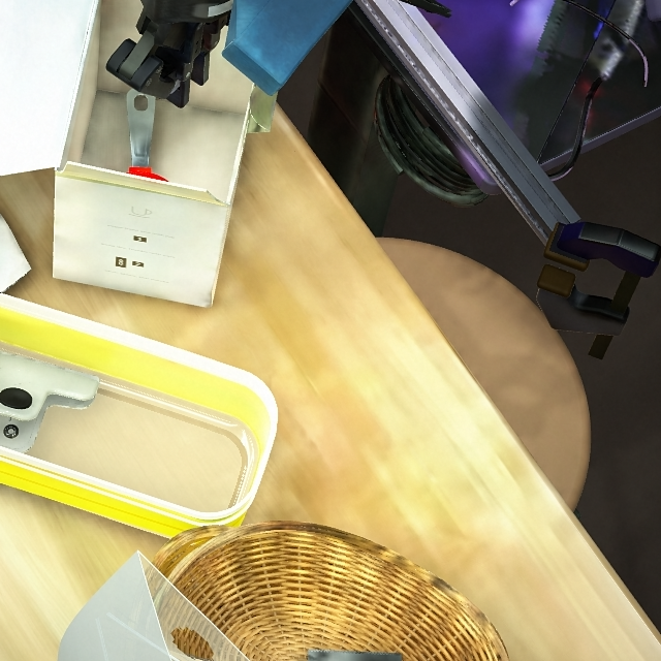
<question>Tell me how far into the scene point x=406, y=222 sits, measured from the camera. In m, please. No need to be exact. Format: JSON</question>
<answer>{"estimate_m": 2.9}</answer>
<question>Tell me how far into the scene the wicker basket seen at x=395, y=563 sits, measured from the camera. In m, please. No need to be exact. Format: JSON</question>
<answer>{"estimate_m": 1.6}</answer>
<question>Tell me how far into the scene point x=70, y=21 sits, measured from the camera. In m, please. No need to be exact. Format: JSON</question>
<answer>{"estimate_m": 1.7}</answer>
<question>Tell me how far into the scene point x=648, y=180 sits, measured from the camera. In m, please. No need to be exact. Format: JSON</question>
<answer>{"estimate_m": 3.0}</answer>
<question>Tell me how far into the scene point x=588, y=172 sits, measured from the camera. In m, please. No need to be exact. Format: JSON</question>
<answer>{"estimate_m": 3.0}</answer>
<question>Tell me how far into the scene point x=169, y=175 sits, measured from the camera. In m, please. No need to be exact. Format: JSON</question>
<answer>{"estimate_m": 1.8}</answer>
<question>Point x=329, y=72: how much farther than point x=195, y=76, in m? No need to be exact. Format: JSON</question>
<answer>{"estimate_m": 0.8}</answer>
